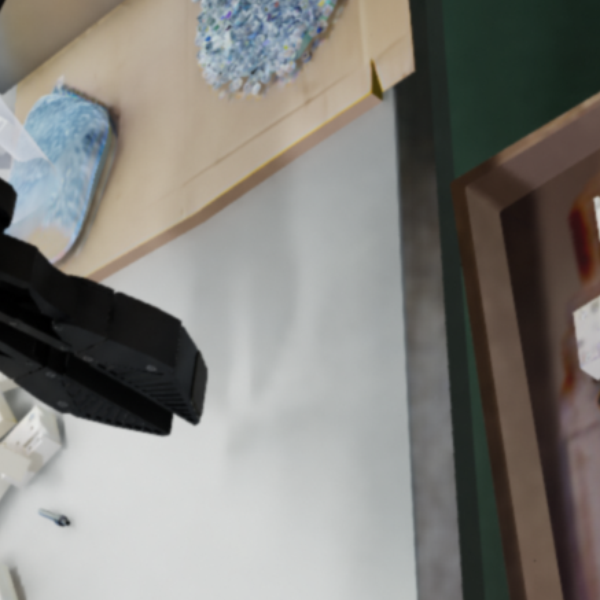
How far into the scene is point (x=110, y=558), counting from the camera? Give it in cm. ~93.9 cm
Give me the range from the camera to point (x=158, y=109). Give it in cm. ~108.3 cm
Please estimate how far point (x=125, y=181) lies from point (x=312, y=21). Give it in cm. ~15.1 cm
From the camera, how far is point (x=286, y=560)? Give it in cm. ~84.7 cm
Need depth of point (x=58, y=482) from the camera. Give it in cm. ~100.1 cm
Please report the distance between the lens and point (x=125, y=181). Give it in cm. ~107.3 cm
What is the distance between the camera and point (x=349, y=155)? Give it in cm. ~94.9 cm
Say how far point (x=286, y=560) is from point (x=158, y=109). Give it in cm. ~33.3 cm
